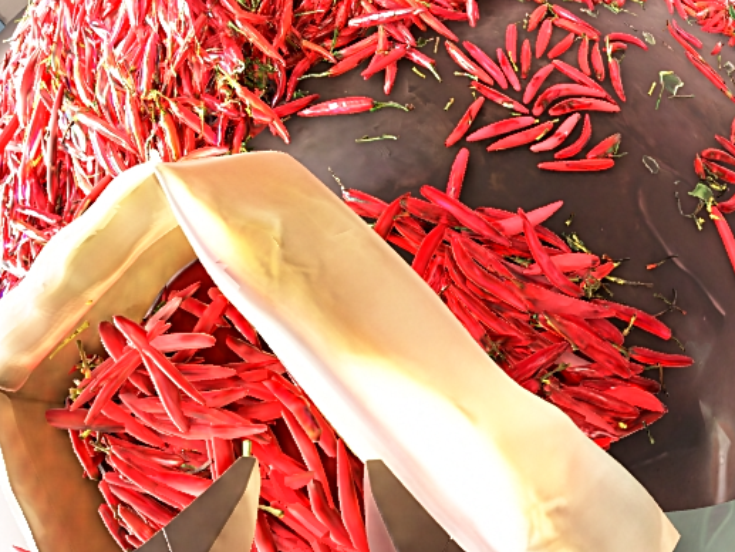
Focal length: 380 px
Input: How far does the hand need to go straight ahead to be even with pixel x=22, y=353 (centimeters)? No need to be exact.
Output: ~15 centimeters.
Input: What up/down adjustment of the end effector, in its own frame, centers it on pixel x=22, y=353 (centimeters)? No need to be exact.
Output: 7 centimeters down.
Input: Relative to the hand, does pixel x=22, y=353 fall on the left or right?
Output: Left.
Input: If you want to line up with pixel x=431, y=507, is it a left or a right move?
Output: Right.
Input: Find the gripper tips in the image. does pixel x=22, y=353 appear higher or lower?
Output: Higher.
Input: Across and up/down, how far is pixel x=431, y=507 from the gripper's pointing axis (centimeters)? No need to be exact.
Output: 5 centimeters to the right; 7 centimeters down.
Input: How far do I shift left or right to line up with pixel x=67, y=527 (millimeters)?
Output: 230 millimeters to the left.
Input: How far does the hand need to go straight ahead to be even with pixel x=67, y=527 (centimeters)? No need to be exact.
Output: ~9 centimeters.
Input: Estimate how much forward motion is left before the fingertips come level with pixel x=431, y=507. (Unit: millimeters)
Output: ~40 millimeters.
